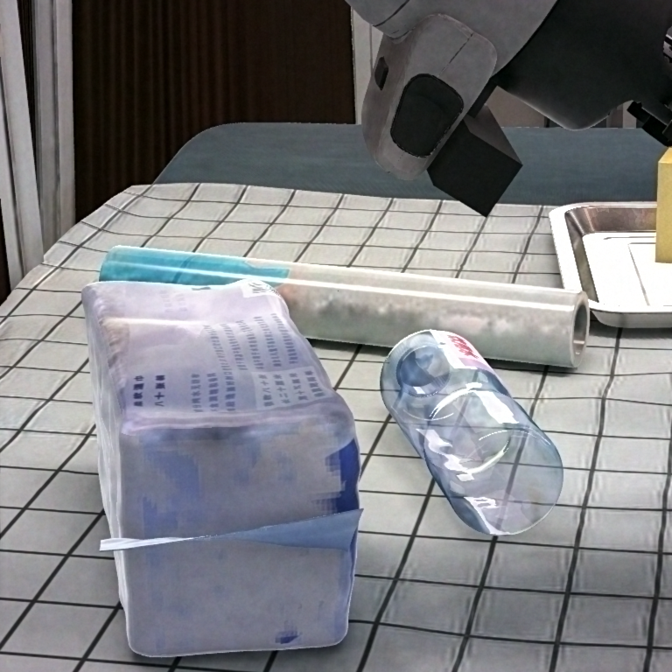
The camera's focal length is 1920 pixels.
Question: Any idea how far the clear plastic water bottle at pixel (437, 405) is from the spot at (53, 488)?
Answer: approx. 7.7 inches

Question: Length of the straight line joining the spot at (255, 265) and the spot at (592, 164)?
Answer: approx. 19.5 inches

Question: Camera distance of the clear plastic water bottle at pixel (437, 405)?
Answer: approx. 36.4 inches

